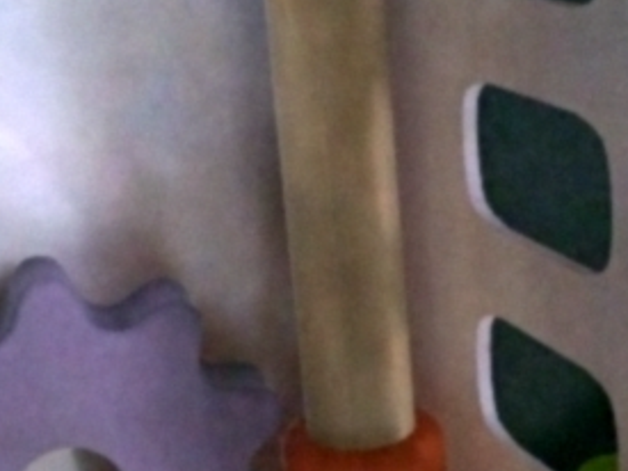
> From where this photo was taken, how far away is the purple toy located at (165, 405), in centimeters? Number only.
17.5
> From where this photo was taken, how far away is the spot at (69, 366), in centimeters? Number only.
17.1
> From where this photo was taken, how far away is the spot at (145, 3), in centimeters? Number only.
17.3
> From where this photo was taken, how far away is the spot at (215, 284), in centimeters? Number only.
18.4
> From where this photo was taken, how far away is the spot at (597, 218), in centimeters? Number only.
20.1
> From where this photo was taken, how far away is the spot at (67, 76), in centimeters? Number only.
17.3
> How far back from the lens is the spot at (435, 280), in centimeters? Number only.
18.2
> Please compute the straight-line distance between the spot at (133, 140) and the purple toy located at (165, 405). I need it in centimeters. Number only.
3.0
